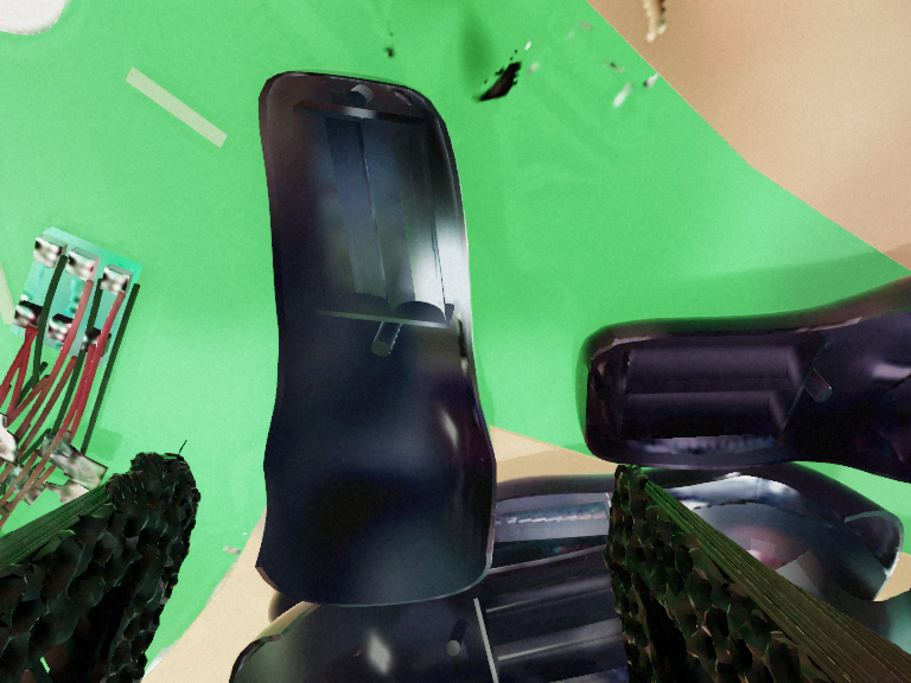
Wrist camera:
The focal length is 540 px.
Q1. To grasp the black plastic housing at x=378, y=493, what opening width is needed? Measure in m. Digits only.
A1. 0.05

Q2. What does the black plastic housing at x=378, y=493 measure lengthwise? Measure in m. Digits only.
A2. 0.15

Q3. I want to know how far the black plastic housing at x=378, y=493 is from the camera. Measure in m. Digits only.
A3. 0.17

